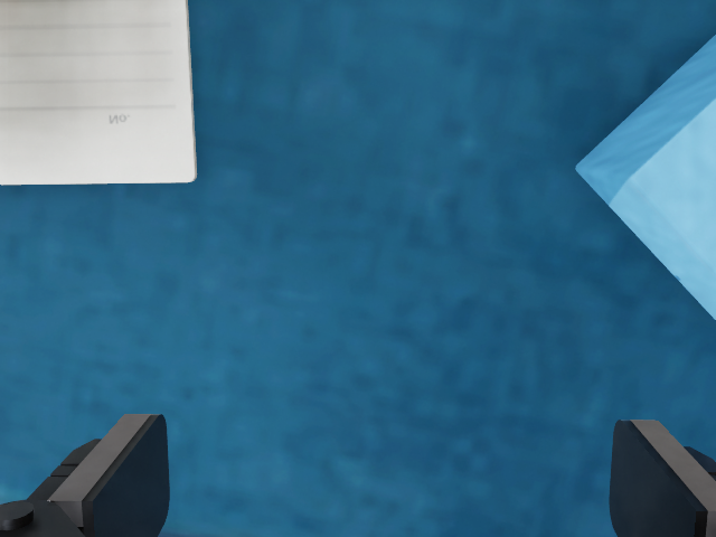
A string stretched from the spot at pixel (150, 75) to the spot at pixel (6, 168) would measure 6 cm.
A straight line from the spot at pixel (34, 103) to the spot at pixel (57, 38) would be 2 cm long.
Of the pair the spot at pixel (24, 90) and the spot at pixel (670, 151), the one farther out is the spot at pixel (24, 90).
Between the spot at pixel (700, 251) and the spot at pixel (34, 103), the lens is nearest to the spot at pixel (700, 251).
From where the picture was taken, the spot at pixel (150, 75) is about 23 cm away.
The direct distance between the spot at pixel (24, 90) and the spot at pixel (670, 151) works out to 19 cm.
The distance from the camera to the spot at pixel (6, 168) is 24 cm.
